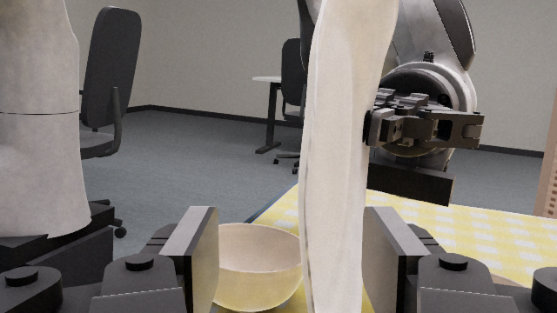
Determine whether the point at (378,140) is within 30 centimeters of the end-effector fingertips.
Yes

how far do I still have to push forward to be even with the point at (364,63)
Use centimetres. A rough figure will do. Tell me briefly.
About 15 centimeters, forward only.

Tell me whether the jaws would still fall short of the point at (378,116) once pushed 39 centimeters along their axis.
No

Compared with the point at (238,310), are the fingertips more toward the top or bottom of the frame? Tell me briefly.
The fingertips are closer to the top edge than the point at (238,310).

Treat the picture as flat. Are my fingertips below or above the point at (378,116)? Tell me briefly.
The fingertips appear below the point at (378,116) in the picture.

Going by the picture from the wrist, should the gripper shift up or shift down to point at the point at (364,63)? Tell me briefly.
Up, toward the point at (364,63).

